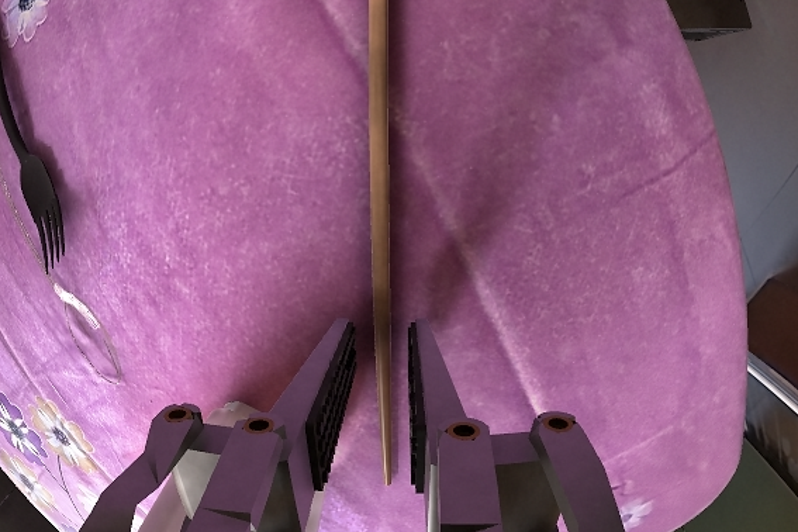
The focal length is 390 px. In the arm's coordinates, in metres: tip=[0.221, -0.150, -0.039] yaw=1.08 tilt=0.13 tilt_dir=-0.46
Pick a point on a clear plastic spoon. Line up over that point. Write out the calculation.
Clear plastic spoon: at (92, 328)
Spot straight below the gripper: (382, 342)
Gap right in the picture ≈ -0.152 m
Gap up in the picture ≈ -0.004 m
Picture right, in the arm's axes = (cos(yaw), sin(yaw)) = (cos(1.08), sin(1.08)) = (0.471, 0.882)
Picture up, in the arm's axes = (-sin(yaw), cos(yaw)) = (-0.882, 0.471)
Move = gap right × picture right + gap up × picture up = -0.152 × (0.471, 0.882) + (-0.004) × (-0.882, 0.471) = (-0.068, -0.136) m
Goal = tip + move = (0.221, -0.150) + (-0.068, -0.136) = (0.153, -0.286) m
Distance to move = √((-0.068)² + (-0.136)²) = 0.152 m
Already lined up (within 0.02 m)? 0.152 ≥ 0.02, so no
